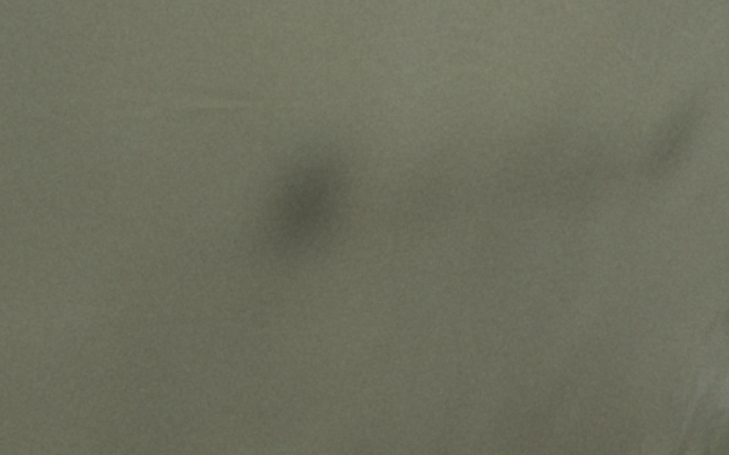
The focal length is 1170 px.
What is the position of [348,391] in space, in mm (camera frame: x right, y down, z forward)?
(-15, 150, 1068)

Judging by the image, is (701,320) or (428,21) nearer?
(428,21)

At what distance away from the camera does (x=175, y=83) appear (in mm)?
774

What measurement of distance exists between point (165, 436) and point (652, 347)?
0.858 meters

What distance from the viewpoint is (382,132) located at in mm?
955

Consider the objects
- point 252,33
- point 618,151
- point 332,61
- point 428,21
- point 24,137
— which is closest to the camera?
point 24,137

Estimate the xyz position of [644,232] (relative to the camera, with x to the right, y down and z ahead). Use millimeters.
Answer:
(339, 7, 1405)

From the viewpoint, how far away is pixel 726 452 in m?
2.015

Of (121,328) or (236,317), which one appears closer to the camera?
(121,328)

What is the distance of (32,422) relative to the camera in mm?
799

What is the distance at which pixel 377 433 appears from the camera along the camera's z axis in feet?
3.726

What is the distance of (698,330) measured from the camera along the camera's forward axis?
167.2 cm

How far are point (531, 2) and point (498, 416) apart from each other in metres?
0.498

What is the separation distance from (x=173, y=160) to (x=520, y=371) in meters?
0.629

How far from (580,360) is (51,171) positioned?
2.779ft

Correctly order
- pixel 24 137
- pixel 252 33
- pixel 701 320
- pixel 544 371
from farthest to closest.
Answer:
1. pixel 701 320
2. pixel 544 371
3. pixel 252 33
4. pixel 24 137

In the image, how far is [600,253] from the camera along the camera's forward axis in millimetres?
1339

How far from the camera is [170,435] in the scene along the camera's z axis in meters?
0.910

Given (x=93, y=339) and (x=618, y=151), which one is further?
(x=618, y=151)

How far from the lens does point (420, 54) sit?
0.950 m

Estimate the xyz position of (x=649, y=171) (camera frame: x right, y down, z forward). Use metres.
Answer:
(0.331, -0.065, 1.347)

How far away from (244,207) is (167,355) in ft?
0.407

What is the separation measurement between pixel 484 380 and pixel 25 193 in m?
0.657
